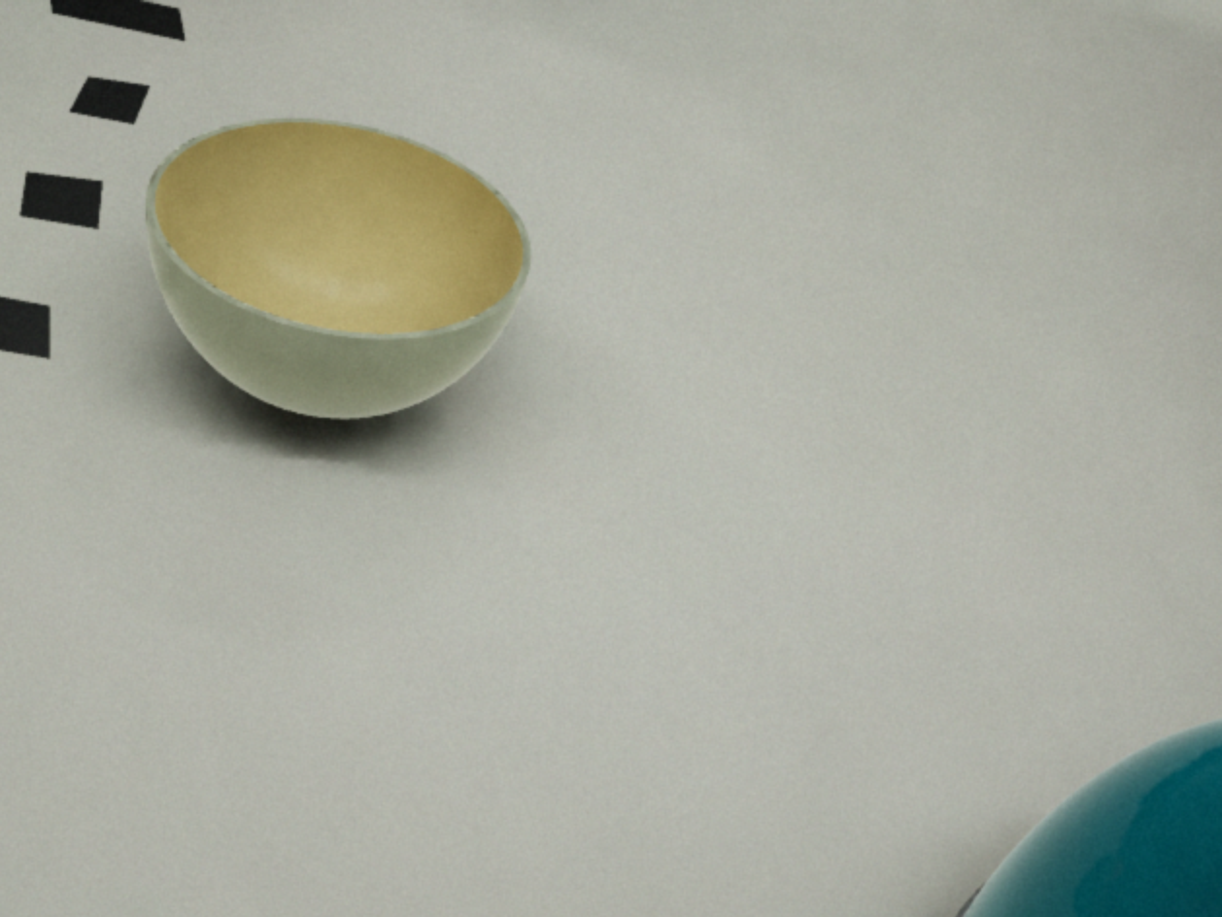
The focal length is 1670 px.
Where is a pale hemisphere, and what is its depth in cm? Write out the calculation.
Position in the image: (393, 313)
Edge pixels: (153, 268), (529, 268)
Apparent span = 529 - 153 = 376 px
True span ~ 7.9 cm
Distance from the camera = focal length * true span / apparent span = 1670 * 7.9 / 376 = 35.1 cm
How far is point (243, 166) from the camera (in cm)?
37.0
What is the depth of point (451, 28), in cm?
50.8
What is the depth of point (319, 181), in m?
0.380
